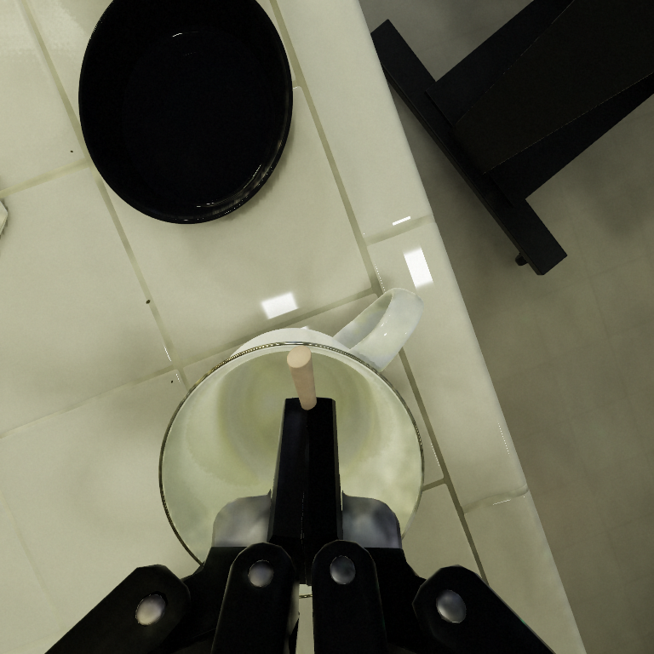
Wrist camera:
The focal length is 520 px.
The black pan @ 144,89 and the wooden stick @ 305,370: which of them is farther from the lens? the black pan
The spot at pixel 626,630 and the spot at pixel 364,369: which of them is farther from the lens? the spot at pixel 626,630
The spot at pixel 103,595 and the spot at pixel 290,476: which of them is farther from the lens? the spot at pixel 103,595
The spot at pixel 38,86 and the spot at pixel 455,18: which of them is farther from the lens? the spot at pixel 455,18
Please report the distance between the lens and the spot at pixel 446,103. about 105 cm
